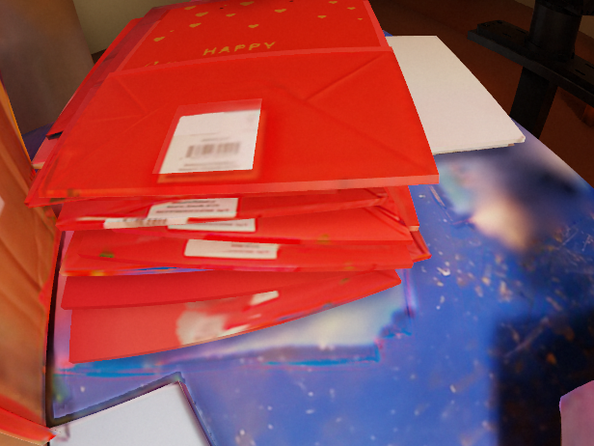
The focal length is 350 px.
Measured point to point, the flat red paper bag at (131,333) and the red gift bag at (326,110) are 156 mm apart.
The red gift bag at (326,110) appears at a camera distance of 159 mm.
The camera is separated from the flat red paper bag at (131,333) by 171 mm.
Pixel (466,422) is at a depth of 136 mm.
The actual distance between pixel (538,380) and pixel (283,233) is close to 155 mm.
Pixel (357,122) lies at roughly 153 mm from the camera.
